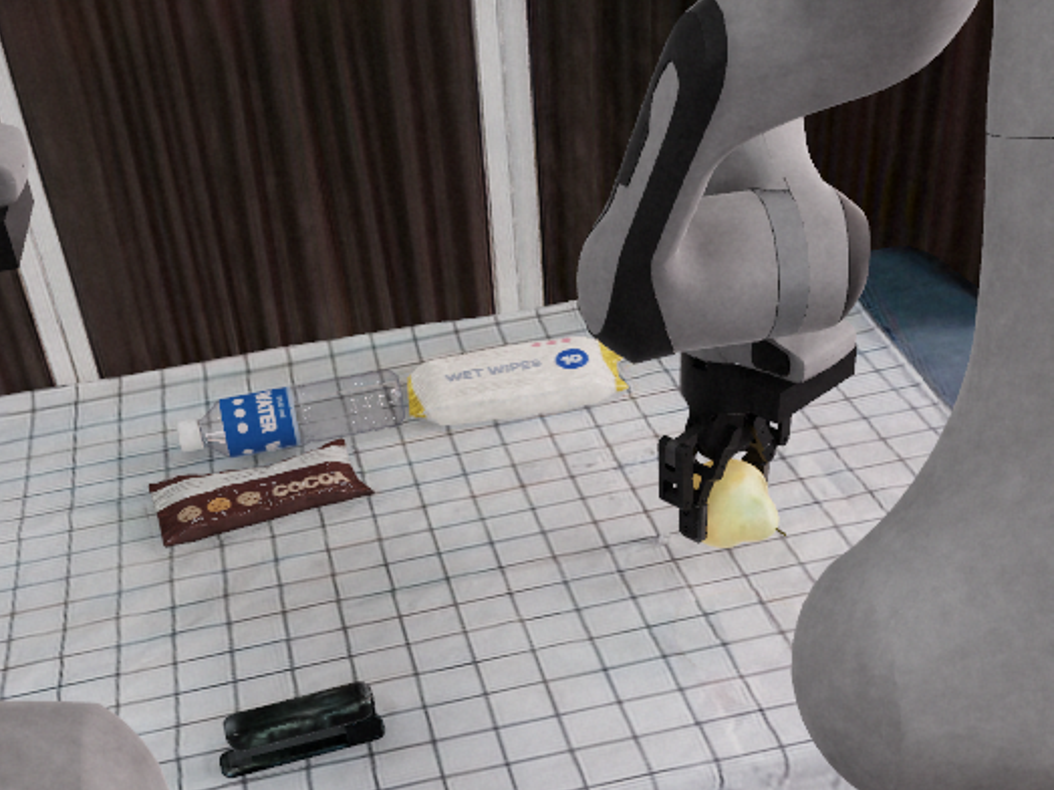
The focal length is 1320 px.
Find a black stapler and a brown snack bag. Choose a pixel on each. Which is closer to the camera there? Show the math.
Black stapler: at (252, 734), depth: about 95.5 cm
Brown snack bag: at (303, 482), depth: about 125.2 cm
Comparison: 95.5 < 125.2
Answer: black stapler
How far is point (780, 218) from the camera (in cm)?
81.4
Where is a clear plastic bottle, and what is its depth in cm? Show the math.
Position in the image: (383, 406)
Edges: (199, 433), (402, 395)
Size in pixels = sqrt((402 - 199)^2 + (433 - 395)^2) = 207 px
True size: about 20.5 cm
Distance = focal length * true size / size in pixels = 1320 * 20.5 / 207 = 130.7 cm
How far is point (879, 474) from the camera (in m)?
1.186
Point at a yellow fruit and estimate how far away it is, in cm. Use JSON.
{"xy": [740, 520], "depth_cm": 104.5}
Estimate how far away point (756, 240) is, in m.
0.809
